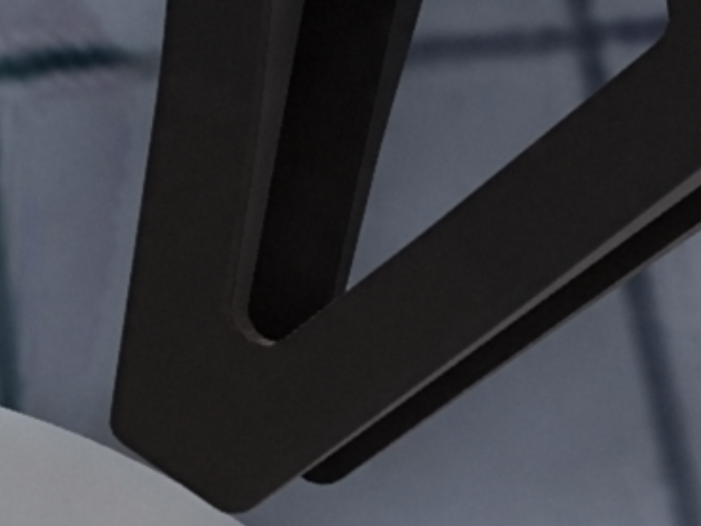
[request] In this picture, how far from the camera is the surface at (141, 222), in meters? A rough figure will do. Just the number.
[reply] 0.25
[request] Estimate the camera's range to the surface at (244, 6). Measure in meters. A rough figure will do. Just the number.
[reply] 0.24
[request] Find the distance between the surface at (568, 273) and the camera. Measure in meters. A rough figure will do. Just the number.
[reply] 0.24
